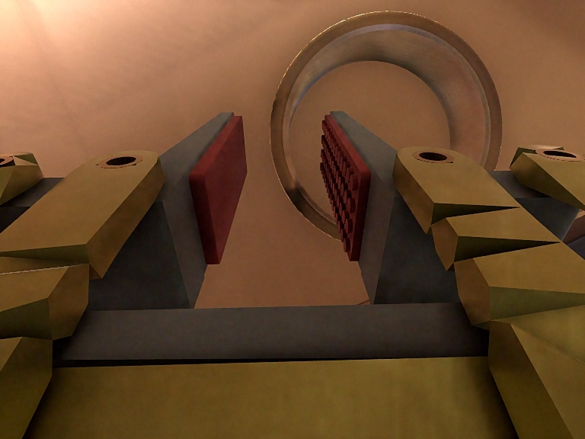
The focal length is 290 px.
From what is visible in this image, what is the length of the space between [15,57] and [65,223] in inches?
5.86

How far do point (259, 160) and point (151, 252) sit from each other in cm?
9.1

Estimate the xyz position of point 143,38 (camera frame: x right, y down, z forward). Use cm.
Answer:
(-6.4, -7.8, 12.4)

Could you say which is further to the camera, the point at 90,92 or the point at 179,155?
the point at 90,92

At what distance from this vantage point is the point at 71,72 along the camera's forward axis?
12.5cm

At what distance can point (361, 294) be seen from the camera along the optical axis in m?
0.135

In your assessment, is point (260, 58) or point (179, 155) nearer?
point (179, 155)

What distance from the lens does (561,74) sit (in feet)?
0.420

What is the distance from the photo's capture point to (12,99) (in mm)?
120

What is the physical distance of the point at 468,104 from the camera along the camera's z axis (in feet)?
0.370

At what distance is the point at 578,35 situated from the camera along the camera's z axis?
0.127m

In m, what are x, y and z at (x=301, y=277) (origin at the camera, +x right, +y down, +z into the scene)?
(0.004, 0.027, 0.134)

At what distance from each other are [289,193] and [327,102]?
51mm

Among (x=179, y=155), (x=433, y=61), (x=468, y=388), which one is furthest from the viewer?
(x=433, y=61)

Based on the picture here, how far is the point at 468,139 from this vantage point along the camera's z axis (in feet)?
0.382

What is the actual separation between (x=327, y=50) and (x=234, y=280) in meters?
0.102

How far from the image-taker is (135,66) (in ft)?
0.411
